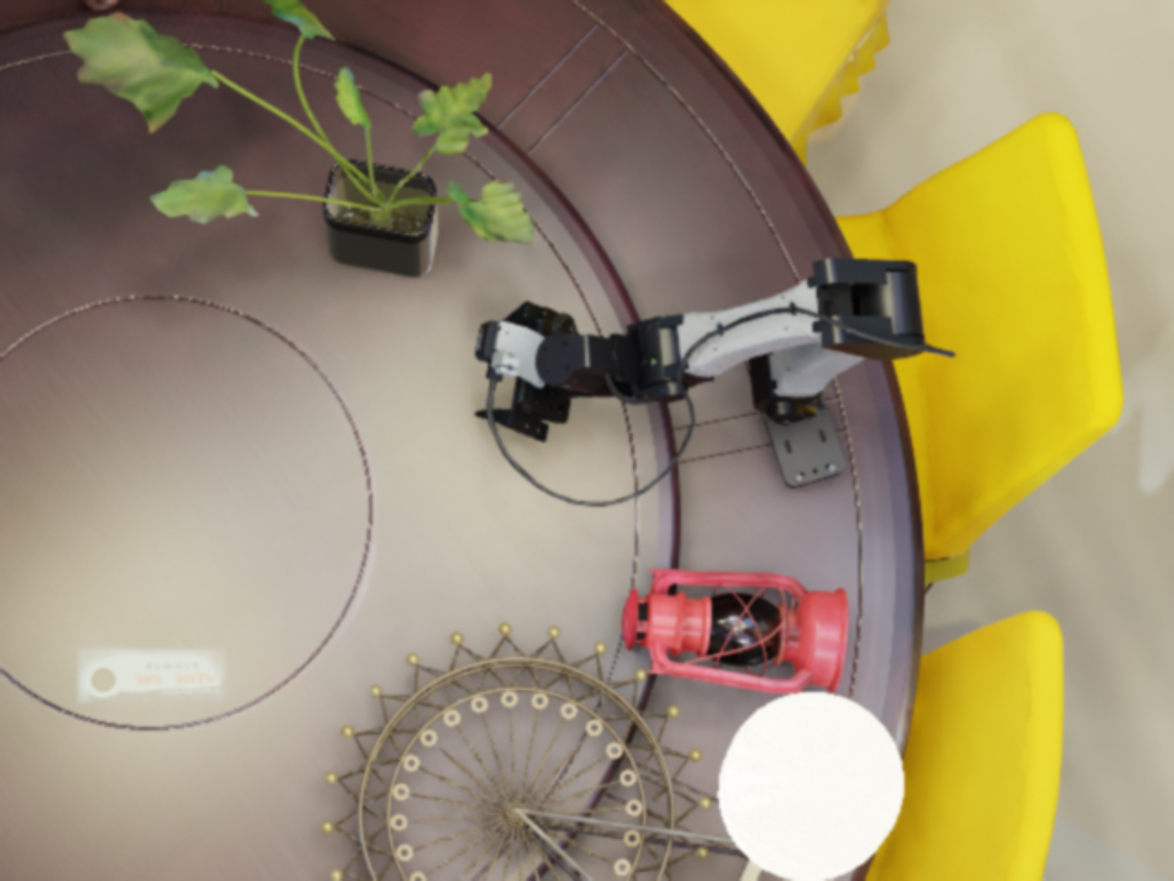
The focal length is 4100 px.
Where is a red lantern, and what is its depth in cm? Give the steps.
Location: (756, 641)
Edge pixels: (623, 608), (847, 645)
Size in pixels = √((847 − 623)² + (645 − 608)²) = 227 px
Real size ≈ 24.4 cm
Depth = focal length × real size ÷ size in pixels = 4100 × 24.4 ÷ 227 = 440.7 cm
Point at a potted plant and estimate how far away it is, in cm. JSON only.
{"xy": [160, 85], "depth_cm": 425.5}
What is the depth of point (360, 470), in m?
4.52
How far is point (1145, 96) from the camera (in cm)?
548.5
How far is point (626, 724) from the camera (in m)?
4.46
